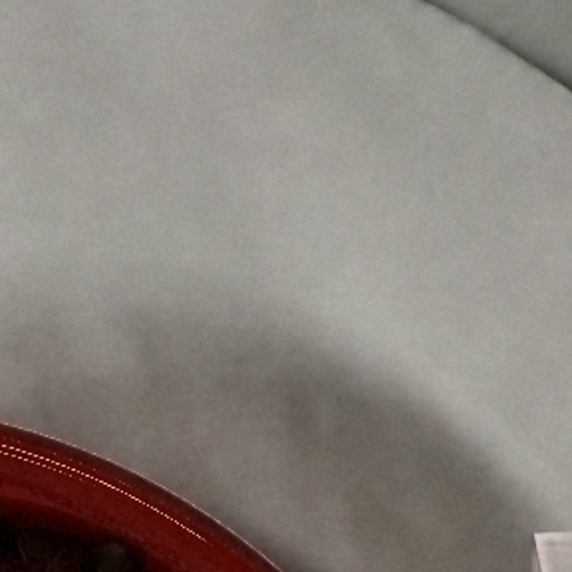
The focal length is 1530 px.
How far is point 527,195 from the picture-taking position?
0.772 feet

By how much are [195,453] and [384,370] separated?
0.110 feet

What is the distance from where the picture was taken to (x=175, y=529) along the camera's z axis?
0.190 m

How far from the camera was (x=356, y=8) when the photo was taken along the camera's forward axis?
9.25 inches

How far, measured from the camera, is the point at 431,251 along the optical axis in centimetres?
23.8

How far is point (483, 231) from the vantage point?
9.33 inches

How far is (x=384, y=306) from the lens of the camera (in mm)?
240

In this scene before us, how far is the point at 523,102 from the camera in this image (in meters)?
0.234

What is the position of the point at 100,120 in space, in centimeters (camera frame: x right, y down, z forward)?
(-2.9, -2.5, 24.2)

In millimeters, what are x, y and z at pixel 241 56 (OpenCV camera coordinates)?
(-7, -35, 238)

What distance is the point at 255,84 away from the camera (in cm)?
23.8

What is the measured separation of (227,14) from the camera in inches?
9.35

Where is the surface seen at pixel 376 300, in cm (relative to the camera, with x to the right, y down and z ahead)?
(1.4, 0.2, 24.0)

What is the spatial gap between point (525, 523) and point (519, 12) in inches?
3.15

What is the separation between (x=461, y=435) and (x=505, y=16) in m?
0.066
